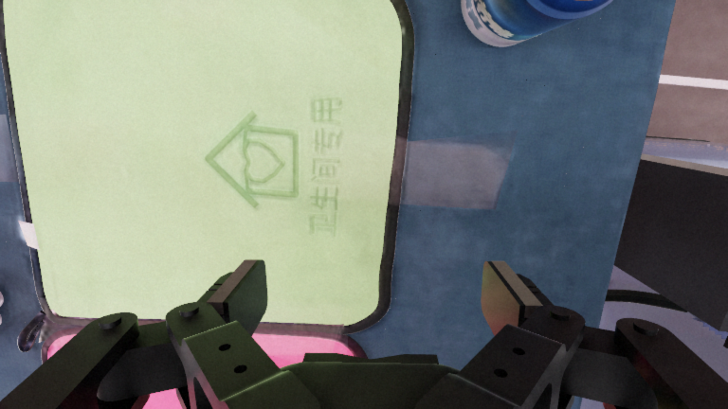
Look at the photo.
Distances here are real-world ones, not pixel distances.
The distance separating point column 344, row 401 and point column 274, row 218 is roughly 24.9cm.
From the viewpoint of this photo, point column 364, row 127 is 29.2cm away.
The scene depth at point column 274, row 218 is 31.0cm.
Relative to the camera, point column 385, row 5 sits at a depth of 27.0cm.
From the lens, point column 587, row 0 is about 17.4cm away.
